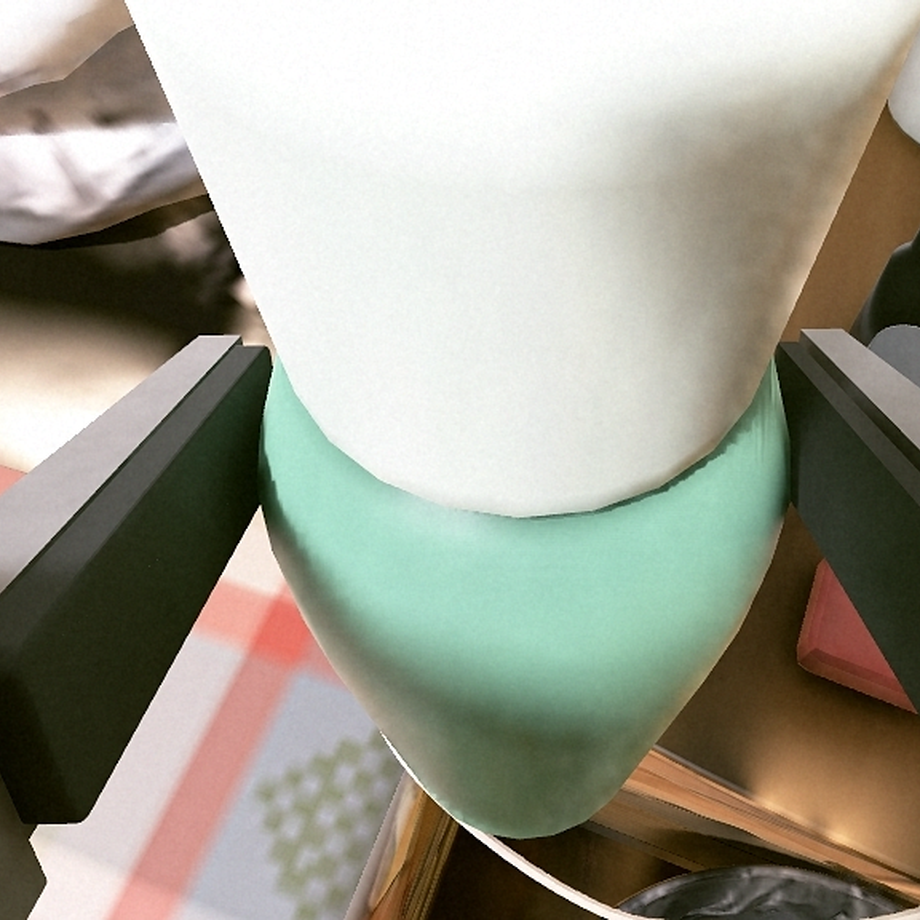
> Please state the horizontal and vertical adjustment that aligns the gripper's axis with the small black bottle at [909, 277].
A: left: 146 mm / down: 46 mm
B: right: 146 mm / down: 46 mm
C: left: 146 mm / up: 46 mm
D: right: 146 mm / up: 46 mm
B
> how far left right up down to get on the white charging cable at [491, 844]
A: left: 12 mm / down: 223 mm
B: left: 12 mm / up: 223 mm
A
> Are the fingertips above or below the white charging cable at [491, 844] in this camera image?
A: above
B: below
A
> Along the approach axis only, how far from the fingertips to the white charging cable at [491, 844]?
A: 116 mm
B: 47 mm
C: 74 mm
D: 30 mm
A
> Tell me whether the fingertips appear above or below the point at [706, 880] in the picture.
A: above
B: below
A
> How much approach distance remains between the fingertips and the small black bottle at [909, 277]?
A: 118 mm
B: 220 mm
B
